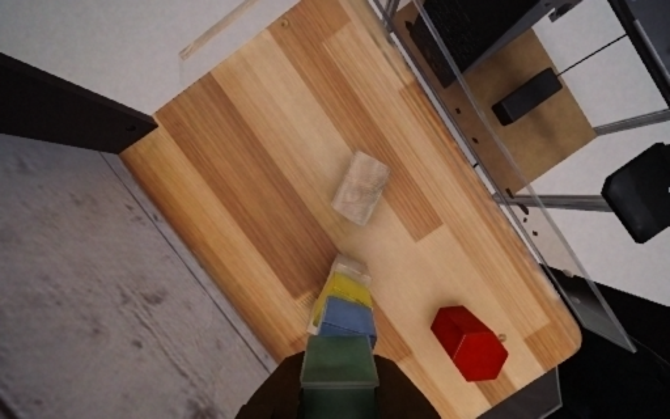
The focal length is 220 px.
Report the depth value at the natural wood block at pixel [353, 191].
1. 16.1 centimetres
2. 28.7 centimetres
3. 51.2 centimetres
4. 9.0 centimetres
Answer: 1. 16.1 centimetres
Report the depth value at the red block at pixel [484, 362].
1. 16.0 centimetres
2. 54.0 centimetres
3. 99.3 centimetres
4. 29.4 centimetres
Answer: 1. 16.0 centimetres
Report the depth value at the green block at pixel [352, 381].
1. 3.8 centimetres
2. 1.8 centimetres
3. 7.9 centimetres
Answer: 3. 7.9 centimetres
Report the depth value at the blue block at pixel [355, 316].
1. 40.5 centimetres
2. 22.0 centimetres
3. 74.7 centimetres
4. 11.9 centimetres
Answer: 4. 11.9 centimetres
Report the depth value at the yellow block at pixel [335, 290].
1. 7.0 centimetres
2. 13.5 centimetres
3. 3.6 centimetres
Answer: 2. 13.5 centimetres
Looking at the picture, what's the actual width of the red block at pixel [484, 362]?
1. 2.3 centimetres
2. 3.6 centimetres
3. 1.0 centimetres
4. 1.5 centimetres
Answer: 2. 3.6 centimetres
